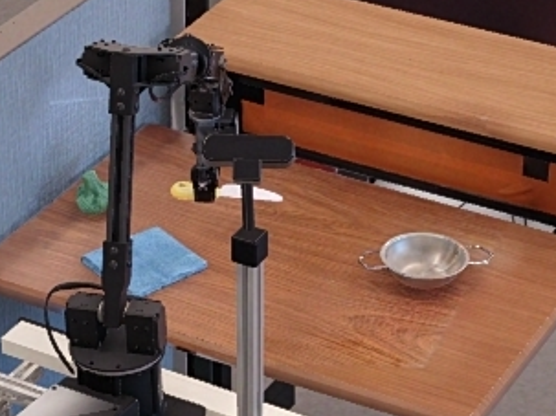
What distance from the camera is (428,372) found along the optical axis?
250.7 centimetres

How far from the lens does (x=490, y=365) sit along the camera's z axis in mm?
2519

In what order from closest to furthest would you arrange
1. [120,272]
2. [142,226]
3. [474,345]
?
[120,272] → [474,345] → [142,226]

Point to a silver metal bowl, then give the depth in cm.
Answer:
(399, 253), 268.1 cm

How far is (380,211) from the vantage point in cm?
278.1

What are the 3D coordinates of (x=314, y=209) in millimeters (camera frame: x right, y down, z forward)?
(43, 2, 2783)

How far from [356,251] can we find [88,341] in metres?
0.44

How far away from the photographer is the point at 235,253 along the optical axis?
2.16 m

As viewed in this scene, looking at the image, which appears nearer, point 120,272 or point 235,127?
point 120,272

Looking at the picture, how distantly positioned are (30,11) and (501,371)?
0.69 metres

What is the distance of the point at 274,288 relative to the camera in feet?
8.67

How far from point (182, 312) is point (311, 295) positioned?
0.478 ft

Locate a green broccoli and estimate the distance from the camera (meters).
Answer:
(98, 191), 2.753 meters

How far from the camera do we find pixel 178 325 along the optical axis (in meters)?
2.58

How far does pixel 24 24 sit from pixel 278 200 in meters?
0.35

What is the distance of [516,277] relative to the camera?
2.66 meters

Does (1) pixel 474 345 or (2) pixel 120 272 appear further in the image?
(1) pixel 474 345

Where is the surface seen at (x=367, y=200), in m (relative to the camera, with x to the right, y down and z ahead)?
(0.107, -0.009, 2.801)

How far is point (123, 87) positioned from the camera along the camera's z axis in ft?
7.60
